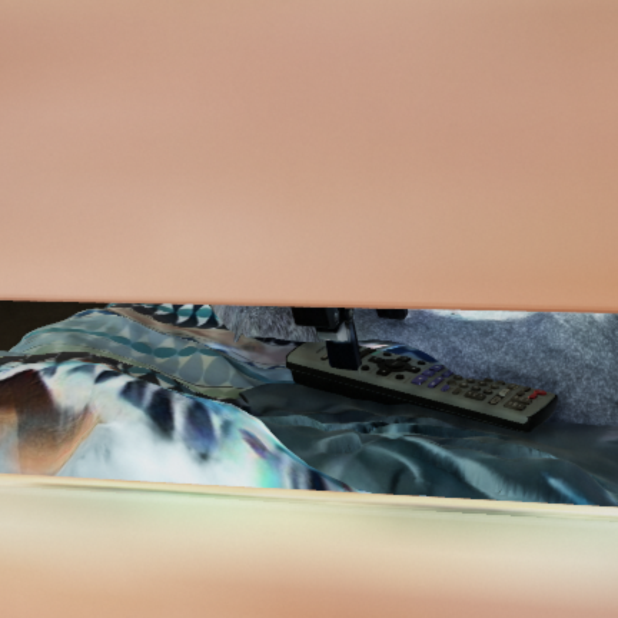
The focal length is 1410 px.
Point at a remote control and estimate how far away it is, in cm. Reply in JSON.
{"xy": [518, 415], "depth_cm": 92.4}
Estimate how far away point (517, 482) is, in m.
0.814
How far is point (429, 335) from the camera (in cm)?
98.3
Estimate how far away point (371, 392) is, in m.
0.991
